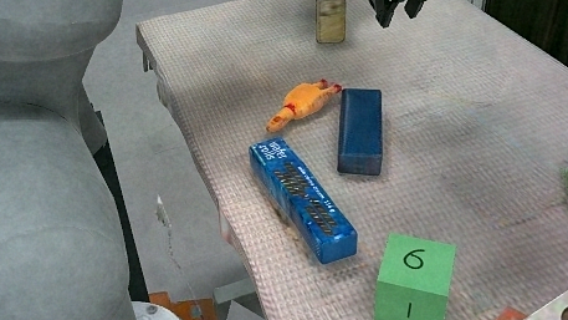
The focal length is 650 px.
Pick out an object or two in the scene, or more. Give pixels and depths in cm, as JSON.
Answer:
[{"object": "luncheon meat can", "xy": [328, 11], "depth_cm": 113.0}, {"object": "blue long cookie package", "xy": [282, 174], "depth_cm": 83.9}, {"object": "dark blue box", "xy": [362, 120], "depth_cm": 92.9}, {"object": "orange rubber chicken", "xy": [298, 96], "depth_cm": 97.5}, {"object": "green numbered cube", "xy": [418, 282], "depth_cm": 66.2}]

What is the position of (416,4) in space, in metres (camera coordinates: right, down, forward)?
(0.184, -0.216, 0.919)

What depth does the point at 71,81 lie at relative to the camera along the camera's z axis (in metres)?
0.400

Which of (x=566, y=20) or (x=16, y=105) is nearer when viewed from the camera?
(x=16, y=105)

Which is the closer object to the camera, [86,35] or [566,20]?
[86,35]

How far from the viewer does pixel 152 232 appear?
183.2cm

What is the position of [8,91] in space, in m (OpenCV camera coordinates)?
(-0.163, -0.040, 0.375)

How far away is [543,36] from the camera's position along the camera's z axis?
5.009 feet

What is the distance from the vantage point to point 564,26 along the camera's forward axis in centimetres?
145.9

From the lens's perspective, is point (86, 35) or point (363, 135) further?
point (363, 135)

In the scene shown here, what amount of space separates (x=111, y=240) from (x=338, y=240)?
456 mm

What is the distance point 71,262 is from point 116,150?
188.1cm

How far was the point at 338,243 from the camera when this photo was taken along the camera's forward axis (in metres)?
0.755

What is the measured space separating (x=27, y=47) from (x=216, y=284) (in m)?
1.421

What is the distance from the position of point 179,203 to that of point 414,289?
1.336m

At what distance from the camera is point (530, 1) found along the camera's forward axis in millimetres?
1535

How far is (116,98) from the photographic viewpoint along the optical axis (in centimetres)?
236.4

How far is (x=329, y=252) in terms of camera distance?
2.489 feet
